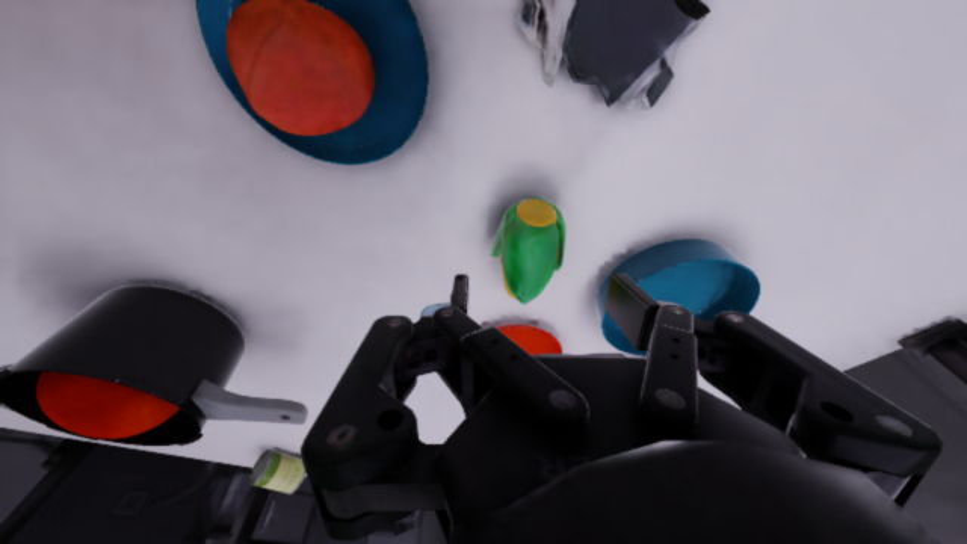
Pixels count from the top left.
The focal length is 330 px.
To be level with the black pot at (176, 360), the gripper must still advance 3.5 cm.
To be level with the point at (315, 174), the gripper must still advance 5.2 cm.
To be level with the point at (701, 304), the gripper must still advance 8.7 cm.
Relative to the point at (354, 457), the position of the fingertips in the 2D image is higher.
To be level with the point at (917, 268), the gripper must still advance 7.6 cm.
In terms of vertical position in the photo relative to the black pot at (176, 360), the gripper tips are further up.
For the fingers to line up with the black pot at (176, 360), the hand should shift 24.4 cm to the left.
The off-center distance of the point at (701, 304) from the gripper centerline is 16.4 cm to the right.
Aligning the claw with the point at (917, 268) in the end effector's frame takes 32.4 cm to the right and 2.4 cm down.
